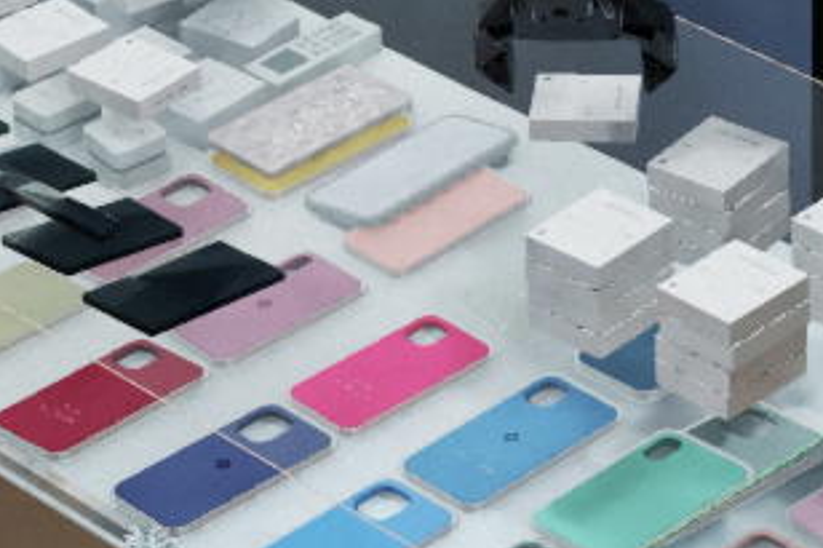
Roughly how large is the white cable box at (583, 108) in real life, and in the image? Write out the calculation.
Real span ≈ 8.2 cm
Edge pixels: (532, 108), (640, 108)
Span in pixels = 640 - 532 = 108 px
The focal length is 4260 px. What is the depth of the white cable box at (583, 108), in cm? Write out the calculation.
Distance from the camera = focal length · real span / span in pixels = 4260 · 8.2 / 108 = 323.4 cm
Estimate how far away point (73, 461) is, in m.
3.179
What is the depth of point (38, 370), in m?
3.281
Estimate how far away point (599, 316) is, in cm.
294.8
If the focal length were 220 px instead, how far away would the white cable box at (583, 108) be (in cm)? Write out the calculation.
Distance from the camera = focal length · real span / span in pixels = 220 · 8.2 / 108 = 16.7 cm
